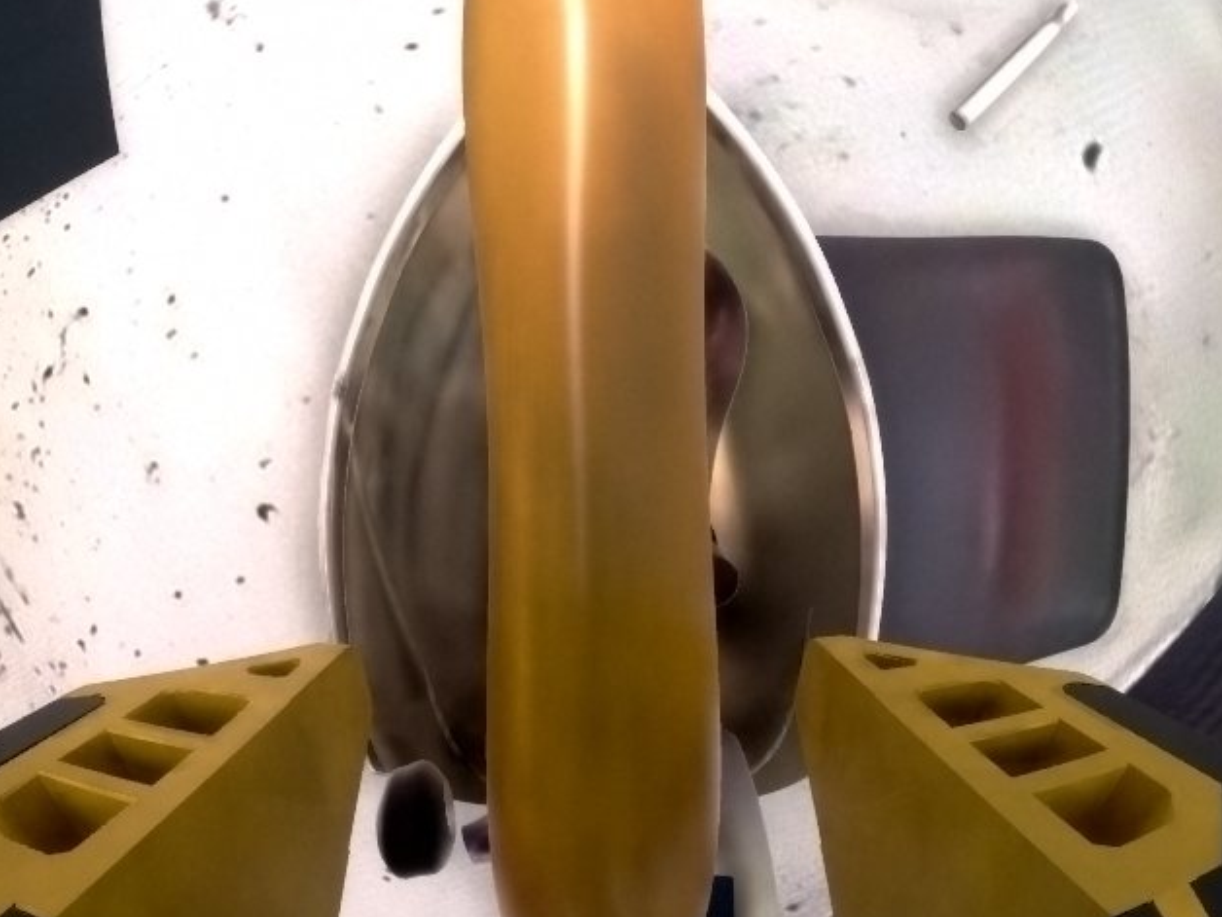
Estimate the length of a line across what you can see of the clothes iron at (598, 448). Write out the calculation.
Actual size ≈ 13.3 cm
Opposite edges: (323, 448), (881, 448)
Apparent size = 881 − 323 = 558 px
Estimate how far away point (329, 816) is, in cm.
7.2
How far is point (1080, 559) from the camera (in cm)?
19.6
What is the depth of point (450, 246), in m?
0.151
